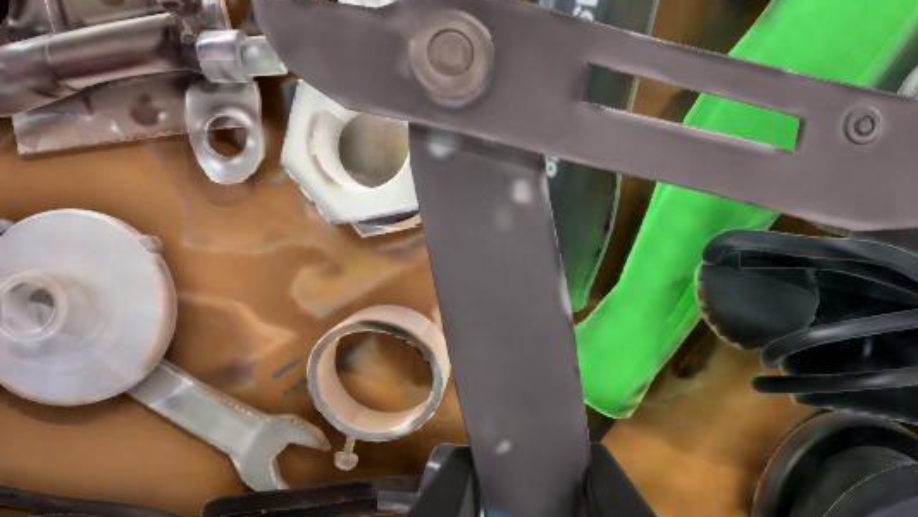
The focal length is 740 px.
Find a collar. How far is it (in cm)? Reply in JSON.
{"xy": [395, 321], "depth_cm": 16.3}
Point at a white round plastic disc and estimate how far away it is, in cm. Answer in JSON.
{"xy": [97, 293], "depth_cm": 16.1}
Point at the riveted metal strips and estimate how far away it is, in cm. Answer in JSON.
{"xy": [472, 126], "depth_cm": 8.4}
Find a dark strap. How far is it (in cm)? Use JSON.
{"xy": [369, 497], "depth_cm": 17.5}
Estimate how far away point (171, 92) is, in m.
0.169
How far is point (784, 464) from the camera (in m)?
0.176
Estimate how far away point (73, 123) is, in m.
0.168
